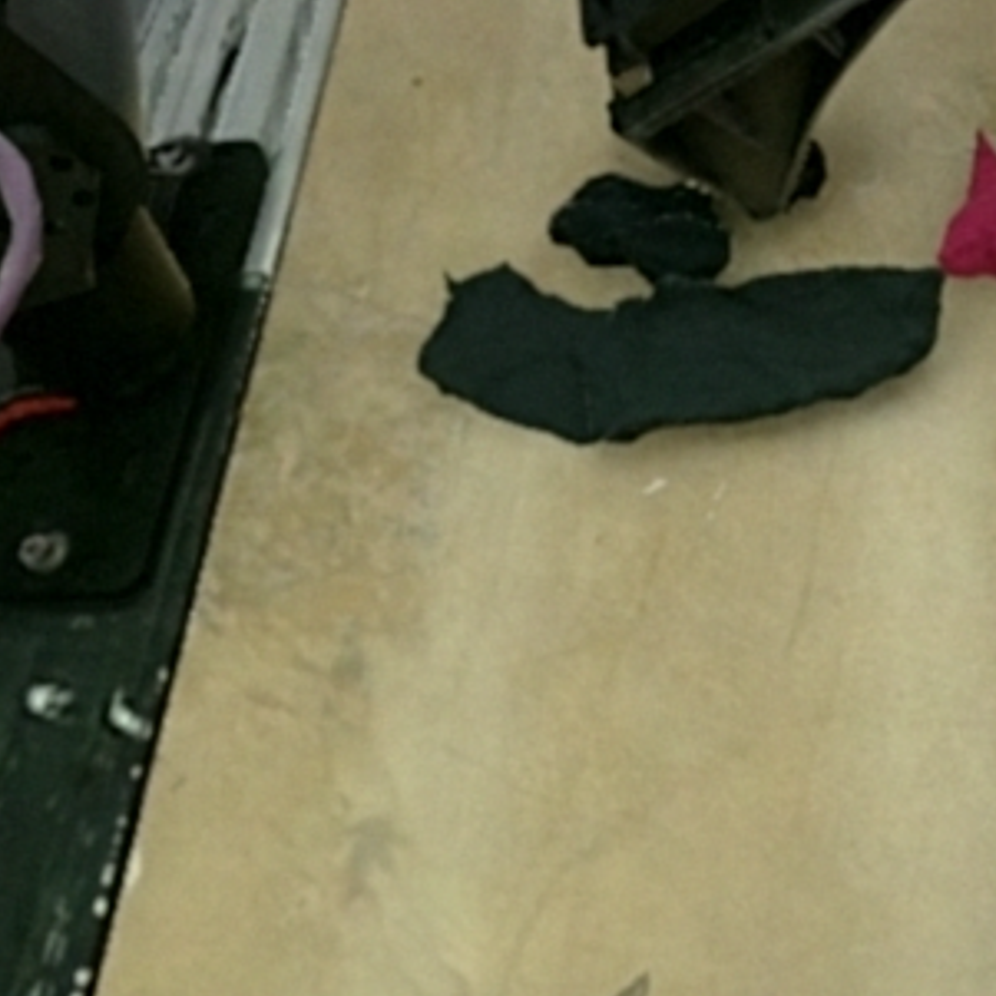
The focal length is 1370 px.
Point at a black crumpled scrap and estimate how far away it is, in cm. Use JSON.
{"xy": [646, 223], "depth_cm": 45.3}
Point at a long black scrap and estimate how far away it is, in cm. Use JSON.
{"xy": [550, 388], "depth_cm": 44.2}
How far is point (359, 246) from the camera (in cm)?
50.3
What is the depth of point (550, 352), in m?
0.448
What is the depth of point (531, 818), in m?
0.361
